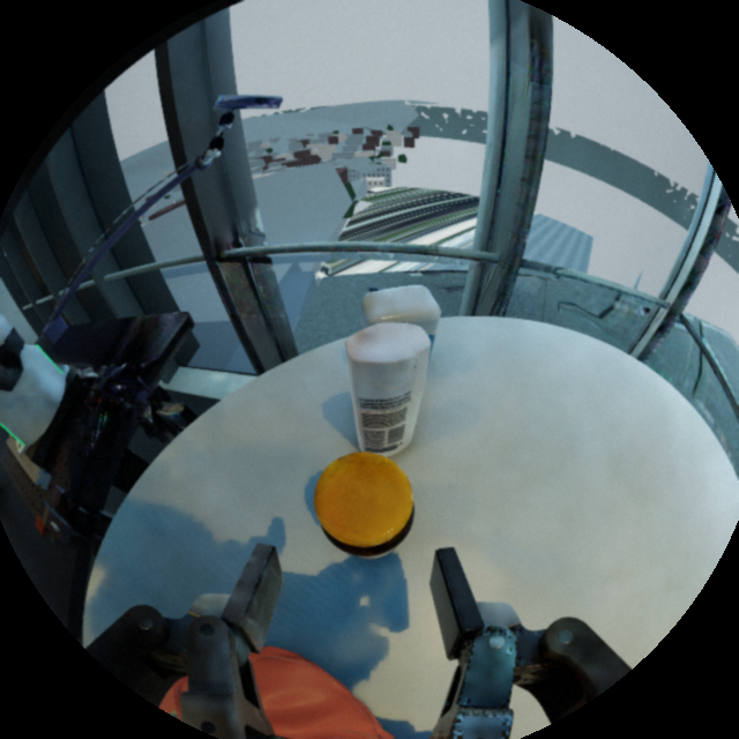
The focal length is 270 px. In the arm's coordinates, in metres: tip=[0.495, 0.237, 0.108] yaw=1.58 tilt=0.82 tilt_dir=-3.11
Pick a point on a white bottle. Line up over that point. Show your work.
White bottle: at (393, 435)
Where the gripper would land: (366, 563)
Error right in the picture ≈ 0.021 m
Error up in the picture ≈ 0.089 m
Picture right, in the arm's axes = (cos(yaw), sin(yaw)) = (cos(1.58), sin(1.58)) = (-0.009, 1.000)
Picture up, in the arm's axes = (-sin(yaw), cos(yaw)) = (-1.000, -0.009)
Move = error right · picture right + error up · picture up = 0.021 · (-0.009, 1.000) + 0.089 · (-1.000, -0.009) = (-0.089, 0.020) m
Target = tip + move = (0.495, 0.237) + (-0.089, 0.020) = (0.406, 0.257) m
Distance to move = √((-0.089)² + 0.020²) = 0.091 m
Already lined up (within 0.02 m)? 0.091 ≥ 0.02, so no
